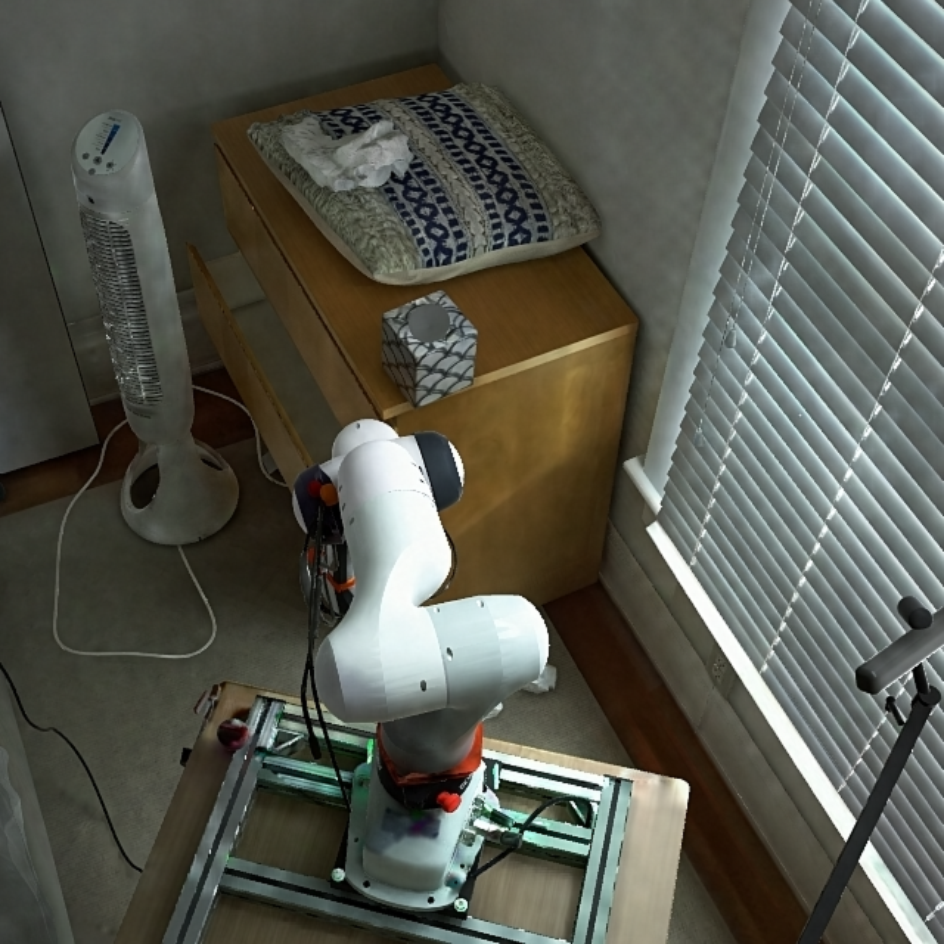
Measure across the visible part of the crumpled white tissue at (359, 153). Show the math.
Real size ≈ 21.7 cm
Endpoints: (287, 151), (414, 156)
Size in the image = √((414 - 287)² + (156 - 151)²) = 127 px
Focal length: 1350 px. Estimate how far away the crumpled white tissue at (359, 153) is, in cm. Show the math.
Distance = focal length · real size / size in the image = 1350 · 21.7 / 127 = 230.7 cm
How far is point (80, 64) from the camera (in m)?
2.466
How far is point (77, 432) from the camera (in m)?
3.004
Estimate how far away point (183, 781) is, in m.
1.760
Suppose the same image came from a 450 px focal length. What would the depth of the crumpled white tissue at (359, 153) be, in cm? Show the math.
Distance = focal length · real size / size in the image = 450 · 21.7 / 127 = 76.9 cm
